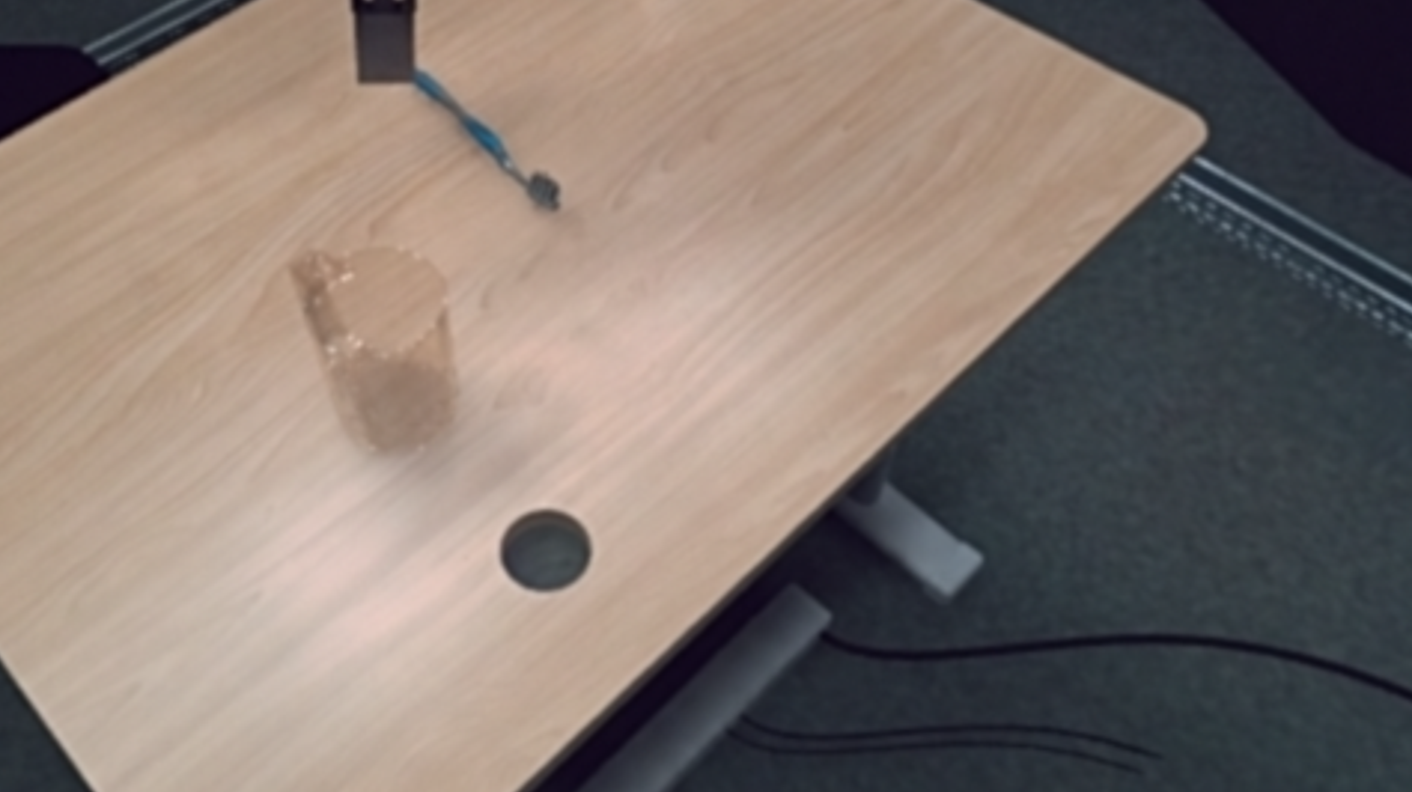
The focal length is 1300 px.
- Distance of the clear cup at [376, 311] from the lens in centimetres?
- 74.7cm
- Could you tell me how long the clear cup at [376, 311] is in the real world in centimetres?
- 12.0cm
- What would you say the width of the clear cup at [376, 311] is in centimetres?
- 7.5cm
